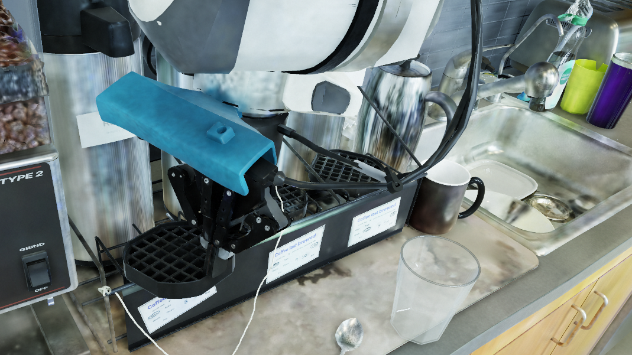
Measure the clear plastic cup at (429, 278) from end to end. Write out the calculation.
Actual size ~ 13.6 cm
Edge pixels: (396, 332), (453, 240)
Size in the image = sqrt((453 - 396)**2 + (332 - 240)**2) = 108 px
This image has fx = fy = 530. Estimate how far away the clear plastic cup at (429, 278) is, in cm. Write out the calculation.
Depth = focal length * actual size / size in the image = 530 * 13.6 / 108 = 66.7 cm
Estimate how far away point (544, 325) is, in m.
1.003
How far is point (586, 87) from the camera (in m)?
1.280
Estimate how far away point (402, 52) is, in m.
0.310
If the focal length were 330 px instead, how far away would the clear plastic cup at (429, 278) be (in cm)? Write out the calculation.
Depth = focal length * actual size / size in the image = 330 * 13.6 / 108 = 41.6 cm
